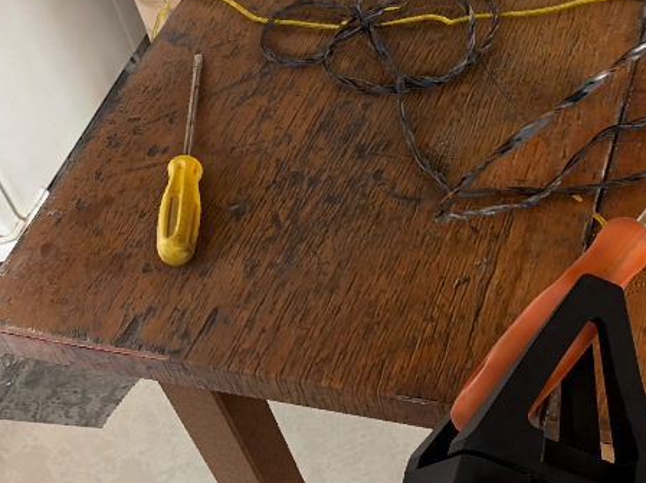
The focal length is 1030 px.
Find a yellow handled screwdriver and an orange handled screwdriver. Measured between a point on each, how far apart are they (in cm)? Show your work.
Yellow handled screwdriver: pixel (186, 203), depth: about 60.9 cm
Orange handled screwdriver: pixel (633, 240), depth: about 34.7 cm
Gap in the image plane: about 20.1 cm
Depth gap = 60.9 - 34.7 = 26.2 cm
Straight-line distance = sqrt(gap in the image plane^2 + depth gap^2) = sqrt(20.1^2 + 26.2^2) = 33.0 cm
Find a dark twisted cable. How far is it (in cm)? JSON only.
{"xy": [343, 36], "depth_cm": 69.7}
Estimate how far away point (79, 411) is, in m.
1.45
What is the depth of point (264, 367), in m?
0.55
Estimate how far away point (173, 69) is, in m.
0.74
